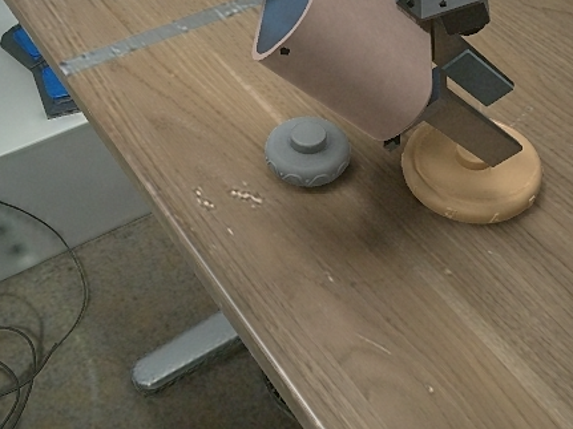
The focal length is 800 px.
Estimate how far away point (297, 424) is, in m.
1.338
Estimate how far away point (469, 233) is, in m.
0.513
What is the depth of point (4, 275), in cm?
153.9
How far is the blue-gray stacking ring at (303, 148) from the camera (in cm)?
54.9
